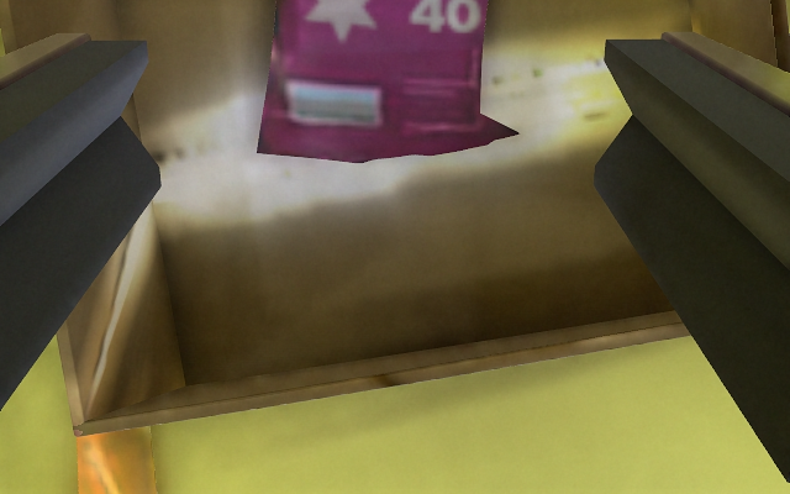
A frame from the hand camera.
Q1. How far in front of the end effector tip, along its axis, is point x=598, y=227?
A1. 1.4 in from the fingertips.

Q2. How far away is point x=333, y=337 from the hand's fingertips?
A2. My estimate: 2.5 in.

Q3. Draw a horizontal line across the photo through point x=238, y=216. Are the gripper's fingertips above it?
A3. Yes.

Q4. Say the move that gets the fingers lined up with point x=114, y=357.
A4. 1.7 in to the left and 1.7 in down to line up with point x=114, y=357.

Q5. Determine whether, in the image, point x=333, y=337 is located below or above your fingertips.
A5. In the image, point x=333, y=337 is below the fingertips.

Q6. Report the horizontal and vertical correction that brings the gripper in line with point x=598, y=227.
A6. It needs 1.6 in to the right and 1.3 in down.

